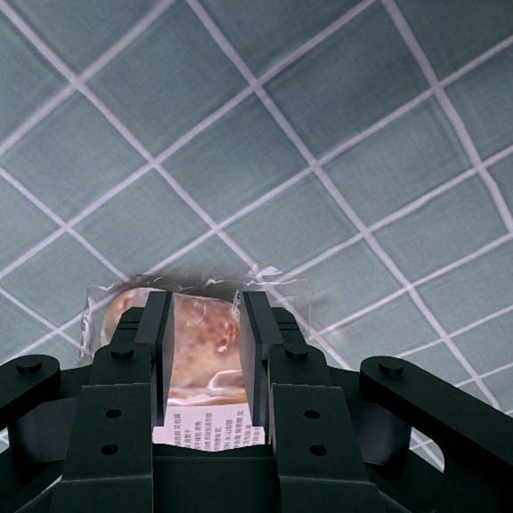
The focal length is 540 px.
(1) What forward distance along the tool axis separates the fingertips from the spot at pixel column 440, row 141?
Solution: around 56 millimetres
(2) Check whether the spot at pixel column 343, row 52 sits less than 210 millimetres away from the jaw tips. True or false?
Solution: true
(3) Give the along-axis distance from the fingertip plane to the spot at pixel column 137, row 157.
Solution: around 59 millimetres
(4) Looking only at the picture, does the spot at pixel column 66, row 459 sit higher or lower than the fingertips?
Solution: lower
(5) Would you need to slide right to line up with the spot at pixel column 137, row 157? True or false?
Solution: false
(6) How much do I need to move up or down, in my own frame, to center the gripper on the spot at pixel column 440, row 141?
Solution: up: 49 millimetres
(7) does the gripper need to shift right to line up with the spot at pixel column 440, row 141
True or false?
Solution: true
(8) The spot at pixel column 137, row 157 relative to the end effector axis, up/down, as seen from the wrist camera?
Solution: up: 42 millimetres
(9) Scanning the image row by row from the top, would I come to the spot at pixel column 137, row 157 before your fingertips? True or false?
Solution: true
